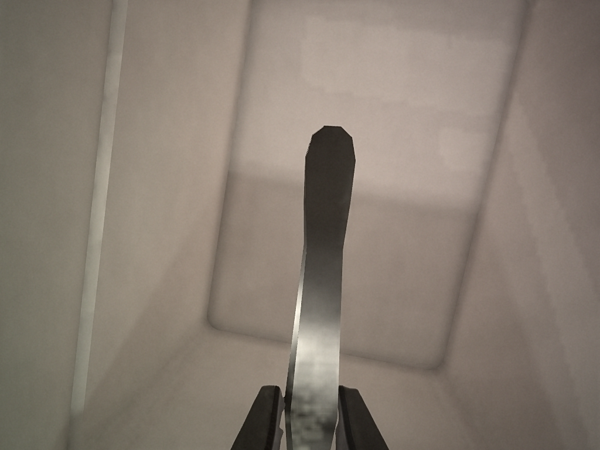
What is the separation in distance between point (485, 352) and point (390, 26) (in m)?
0.212

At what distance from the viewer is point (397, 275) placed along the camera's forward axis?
26.4 cm

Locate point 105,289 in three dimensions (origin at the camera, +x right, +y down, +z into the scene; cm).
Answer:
(-7.8, 2.6, 15.1)

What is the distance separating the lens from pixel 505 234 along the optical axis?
222 millimetres

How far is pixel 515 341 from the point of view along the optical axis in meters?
0.199

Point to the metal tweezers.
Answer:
[319,341]

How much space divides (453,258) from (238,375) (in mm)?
163

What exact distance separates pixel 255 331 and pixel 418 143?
175mm

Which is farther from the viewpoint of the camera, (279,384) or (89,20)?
(279,384)

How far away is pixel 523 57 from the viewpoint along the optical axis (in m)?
0.235

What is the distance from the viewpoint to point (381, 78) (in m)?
0.249

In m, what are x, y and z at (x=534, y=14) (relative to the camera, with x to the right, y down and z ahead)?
(0.144, -0.129, 0.231)

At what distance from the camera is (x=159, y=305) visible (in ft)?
0.655

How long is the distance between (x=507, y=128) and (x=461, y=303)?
0.119 metres

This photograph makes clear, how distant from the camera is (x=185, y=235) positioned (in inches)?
8.48

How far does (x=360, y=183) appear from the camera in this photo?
0.258 m

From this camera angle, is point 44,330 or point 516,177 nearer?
point 44,330
